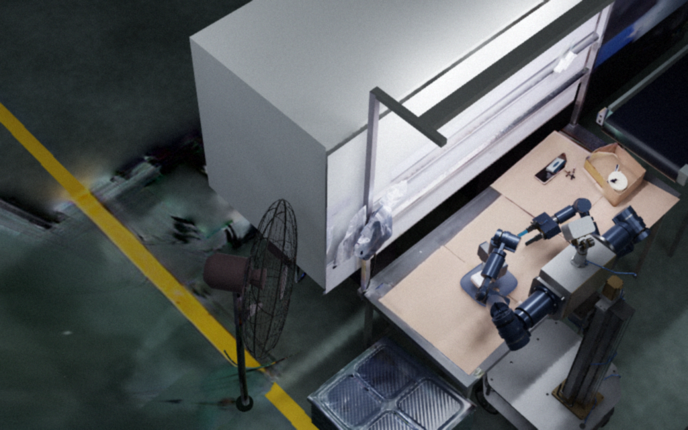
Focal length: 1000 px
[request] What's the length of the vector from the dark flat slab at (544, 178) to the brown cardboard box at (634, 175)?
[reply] About 0.47 meters
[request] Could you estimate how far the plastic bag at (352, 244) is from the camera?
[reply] About 4.28 meters
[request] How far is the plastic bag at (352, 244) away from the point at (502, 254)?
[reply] About 0.66 meters
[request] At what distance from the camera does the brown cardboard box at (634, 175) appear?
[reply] About 5.16 meters
